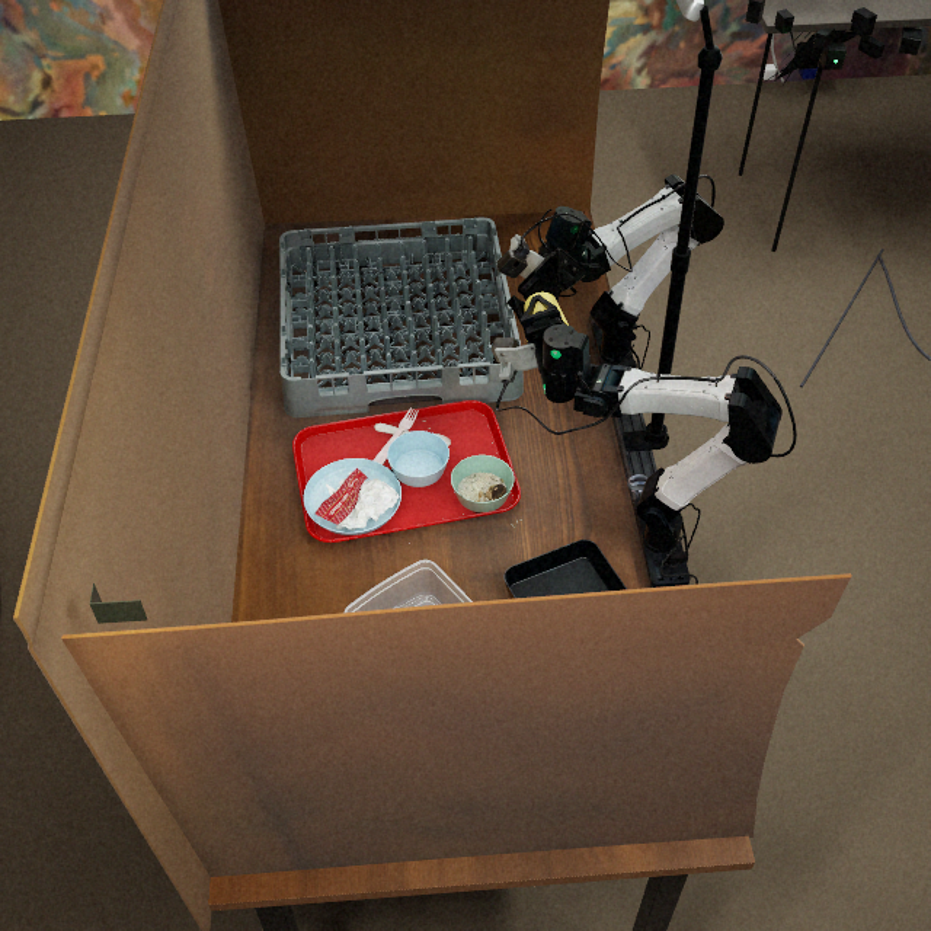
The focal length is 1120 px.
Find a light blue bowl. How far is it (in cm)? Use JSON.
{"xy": [405, 454], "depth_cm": 221.0}
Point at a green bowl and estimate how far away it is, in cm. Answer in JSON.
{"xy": [466, 470], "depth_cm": 215.8}
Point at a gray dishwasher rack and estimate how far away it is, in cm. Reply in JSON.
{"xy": [480, 240], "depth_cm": 260.3}
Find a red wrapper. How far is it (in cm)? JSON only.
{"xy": [342, 499], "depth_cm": 209.9}
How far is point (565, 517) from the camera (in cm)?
211.7
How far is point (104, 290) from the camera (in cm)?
133.3
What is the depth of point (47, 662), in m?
1.069
